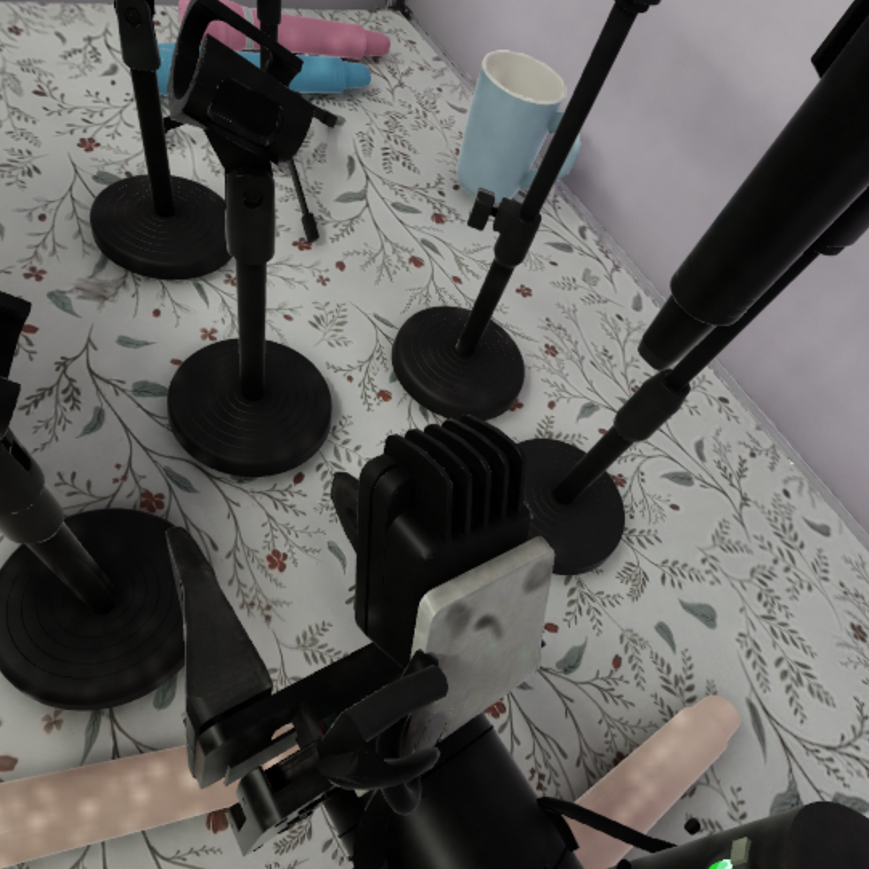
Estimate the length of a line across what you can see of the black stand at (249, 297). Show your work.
Real span ≈ 23.6 cm
Edges: (249, 22), (249, 476)
Apparent span = 476 - 22 = 454 px
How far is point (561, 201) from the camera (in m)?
0.641
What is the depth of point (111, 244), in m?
0.433
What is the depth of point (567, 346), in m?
0.528
